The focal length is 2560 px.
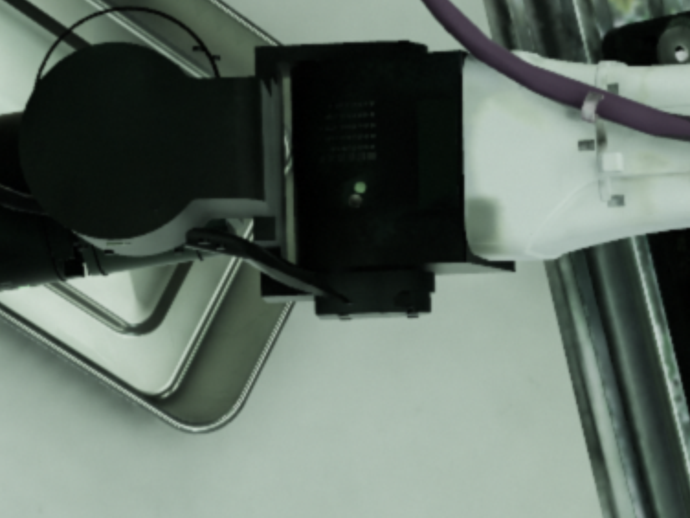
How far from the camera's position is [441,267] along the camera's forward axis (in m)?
0.809

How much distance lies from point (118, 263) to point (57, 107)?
91 millimetres

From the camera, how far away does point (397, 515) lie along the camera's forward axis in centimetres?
108.0

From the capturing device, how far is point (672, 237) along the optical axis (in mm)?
1139

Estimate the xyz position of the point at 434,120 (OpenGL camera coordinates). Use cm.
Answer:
(2.7, 4.3, -79.1)

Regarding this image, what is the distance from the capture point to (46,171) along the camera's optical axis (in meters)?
0.738

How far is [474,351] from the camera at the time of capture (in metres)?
1.105

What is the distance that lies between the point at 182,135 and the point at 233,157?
16mm

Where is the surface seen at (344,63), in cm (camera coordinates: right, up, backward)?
(0.0, 6.1, -80.3)

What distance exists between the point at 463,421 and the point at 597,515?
0.260 ft

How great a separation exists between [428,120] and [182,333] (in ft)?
0.888

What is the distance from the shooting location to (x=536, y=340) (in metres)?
1.121

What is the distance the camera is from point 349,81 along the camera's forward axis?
2.630ft

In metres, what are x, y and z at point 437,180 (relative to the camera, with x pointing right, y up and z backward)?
(0.028, 0.024, -0.789)

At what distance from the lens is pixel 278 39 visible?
107.0 centimetres

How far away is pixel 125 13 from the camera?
3.388 ft
